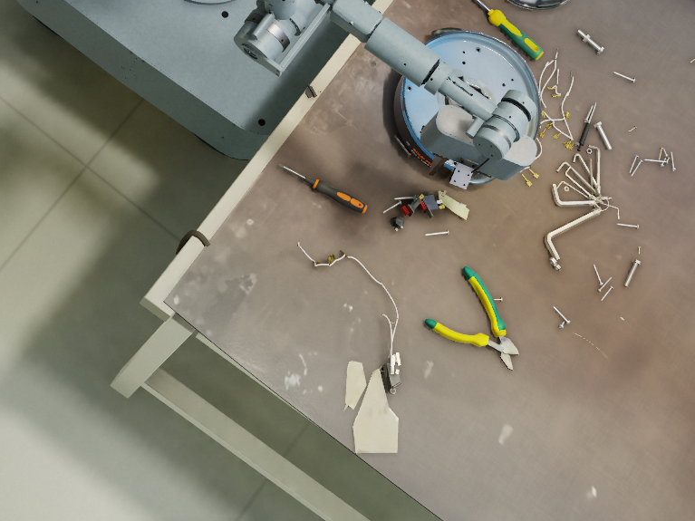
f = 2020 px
What's the camera depth reading for the spot at (350, 253)? Reply in plain English.
Answer: Looks like 10.4 feet.
What's the camera depth reading for the spot at (188, 73)? Reply in plain English.
Answer: Looks like 11.2 feet.
What's the camera depth reading for the white wire harness located at (567, 146)? Reply in plain English.
Answer: Looks like 11.0 feet.
